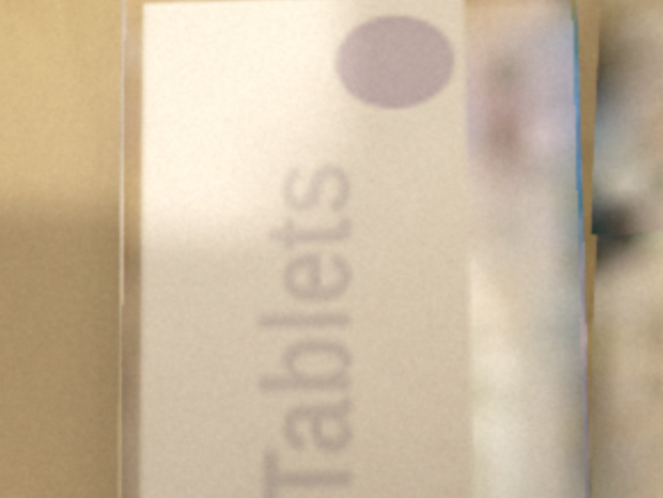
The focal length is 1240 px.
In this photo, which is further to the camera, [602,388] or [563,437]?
[602,388]

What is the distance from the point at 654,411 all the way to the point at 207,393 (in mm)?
68

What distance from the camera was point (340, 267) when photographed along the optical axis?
175mm

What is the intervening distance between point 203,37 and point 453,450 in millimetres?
69

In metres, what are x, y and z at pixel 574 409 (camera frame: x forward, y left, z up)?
(0.167, -0.033, -0.022)

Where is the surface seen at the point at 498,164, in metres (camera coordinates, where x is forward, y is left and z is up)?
(0.172, -0.023, 0.012)

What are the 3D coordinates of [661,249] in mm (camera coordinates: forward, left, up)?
(189, -51, 0)

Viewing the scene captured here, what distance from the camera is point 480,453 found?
169 mm

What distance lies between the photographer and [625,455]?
18.8 cm

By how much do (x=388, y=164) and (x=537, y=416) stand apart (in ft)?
0.13

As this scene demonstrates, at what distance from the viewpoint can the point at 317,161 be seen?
17.6 centimetres

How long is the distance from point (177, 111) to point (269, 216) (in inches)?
0.79

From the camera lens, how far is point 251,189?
17.8 cm

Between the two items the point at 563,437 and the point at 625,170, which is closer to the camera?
the point at 563,437

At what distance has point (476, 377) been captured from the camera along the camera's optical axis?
17.0 centimetres

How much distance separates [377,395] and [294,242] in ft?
0.08

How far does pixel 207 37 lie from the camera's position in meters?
0.18

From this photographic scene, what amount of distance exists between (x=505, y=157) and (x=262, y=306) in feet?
0.13

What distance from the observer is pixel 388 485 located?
0.17 metres

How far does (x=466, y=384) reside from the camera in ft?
0.56
